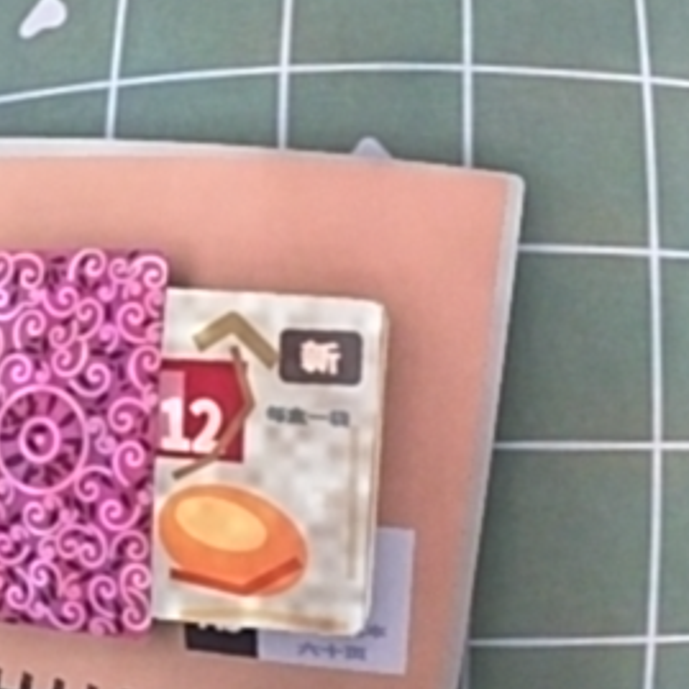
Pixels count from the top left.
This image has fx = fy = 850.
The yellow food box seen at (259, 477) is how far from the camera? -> 7.2 in
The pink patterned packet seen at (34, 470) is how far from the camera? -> 7.3 in
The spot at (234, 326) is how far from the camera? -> 7.4 in
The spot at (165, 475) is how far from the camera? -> 7.3 in
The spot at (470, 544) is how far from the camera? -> 7.8 in
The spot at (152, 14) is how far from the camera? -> 9.0 in
